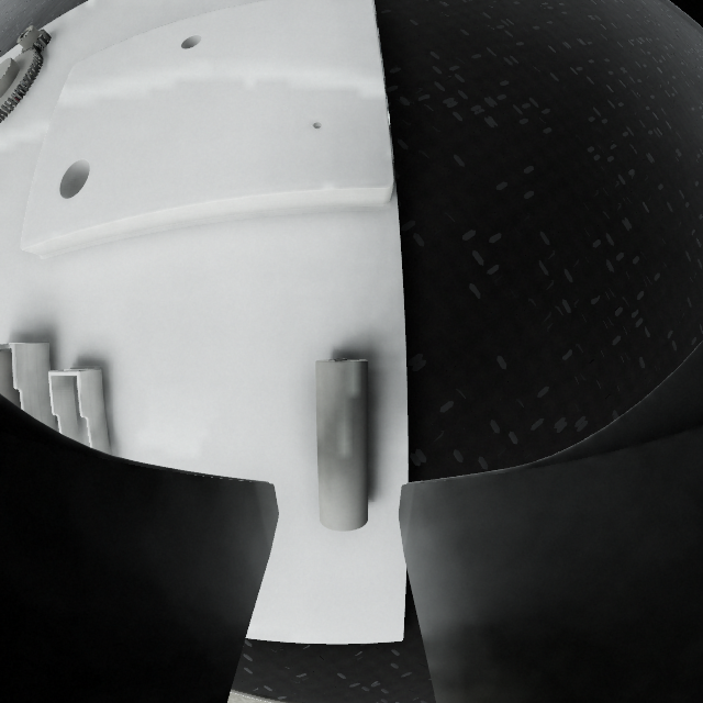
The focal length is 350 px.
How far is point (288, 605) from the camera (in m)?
0.108
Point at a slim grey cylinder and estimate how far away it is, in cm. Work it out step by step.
Pixel: (343, 497)
Edge pixels: (317, 444), (367, 444)
Size in pixels = 367 - 317 = 50 px
True size: about 1.4 cm
Depth = focal length * true size / size in pixels = 350 * 1.4 / 50 = 9.8 cm
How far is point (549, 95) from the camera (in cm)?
11.2
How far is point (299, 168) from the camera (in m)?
0.093
